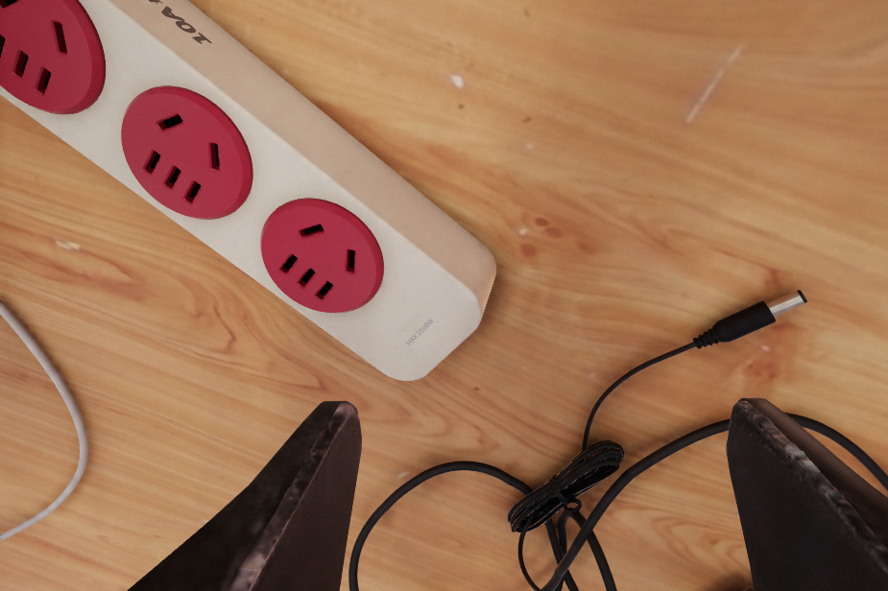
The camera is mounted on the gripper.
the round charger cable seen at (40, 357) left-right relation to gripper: Left
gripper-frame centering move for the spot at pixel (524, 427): Right by 0.004 meters, down by 0.057 meters
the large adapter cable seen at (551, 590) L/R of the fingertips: Right
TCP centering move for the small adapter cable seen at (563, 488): Right by 0.019 meters, down by 0.081 meters
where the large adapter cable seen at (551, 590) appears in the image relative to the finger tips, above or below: Below
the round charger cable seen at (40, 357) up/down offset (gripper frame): Down by 0.039 meters
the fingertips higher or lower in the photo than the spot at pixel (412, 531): Higher
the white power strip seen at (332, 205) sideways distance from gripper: Left by 0.053 meters
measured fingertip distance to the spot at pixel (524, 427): 0.110 meters
